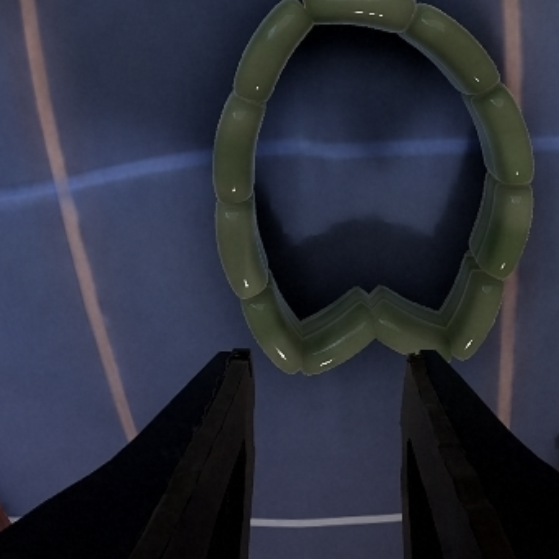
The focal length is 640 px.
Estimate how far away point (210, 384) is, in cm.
8.2
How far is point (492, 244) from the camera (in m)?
0.113
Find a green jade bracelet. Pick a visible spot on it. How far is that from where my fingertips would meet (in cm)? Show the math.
Where the fingertips would meet: pixel (327, 382), depth ~ 9.9 cm
Green jade bracelet: pixel (267, 303), depth ~ 11.4 cm
Ahead = object depth - fingertip depth = 11.4 - 9.9 = 1.5 cm
Right of the fingertips ~ -1.1 cm
Down from the fingertips ~ -1.1 cm
Distance = sqrt(ahead**2 + right**2 + down**2) = sqrt(1.5**2 + (-1.1)**2 + (-1.1)**2) = 2.2 cm
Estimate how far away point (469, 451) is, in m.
0.063
